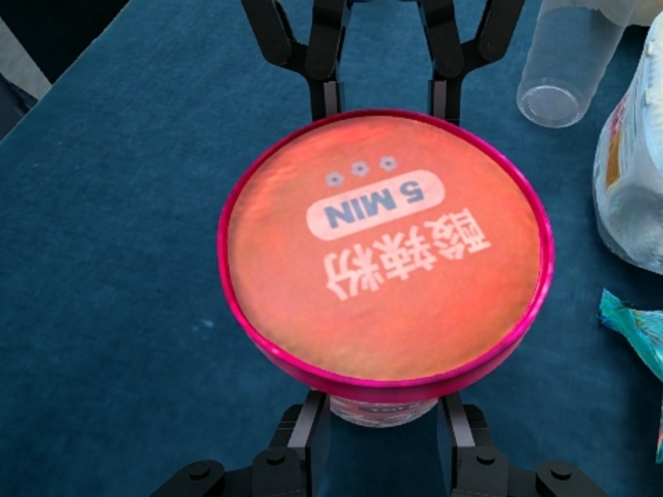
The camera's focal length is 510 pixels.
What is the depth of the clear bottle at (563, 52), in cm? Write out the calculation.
True span ≈ 5.5 cm
Endpoints: (533, 39), (605, 70)
Apparent span = √((605 − 533)² + (70 − 39)²) = 78 px
Distance = focal length × true span ÷ apparent span = 510 × 5.5 ÷ 78 = 36.0 cm
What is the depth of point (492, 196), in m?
0.191
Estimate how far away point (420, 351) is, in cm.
15.7
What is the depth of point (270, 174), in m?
0.195
